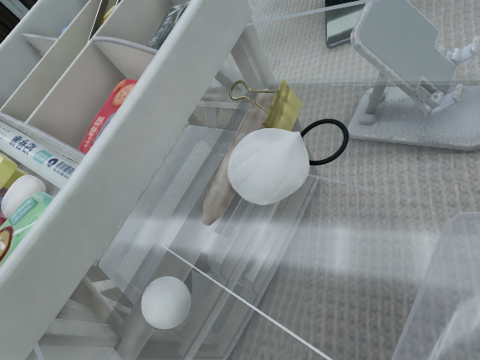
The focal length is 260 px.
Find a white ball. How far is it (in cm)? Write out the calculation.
Position in the image: (160, 306)
Endpoints: (141, 302), (190, 302)
Size in the image = 190 - 141 = 49 px
Real size ≈ 2.3 cm
Distance from the camera = focal length · real size / size in the image = 260 · 2.3 / 49 = 12.2 cm
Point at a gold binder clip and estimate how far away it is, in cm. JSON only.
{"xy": [290, 103], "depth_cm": 15.4}
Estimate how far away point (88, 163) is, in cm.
10.1
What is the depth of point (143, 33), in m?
0.155
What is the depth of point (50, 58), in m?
0.163
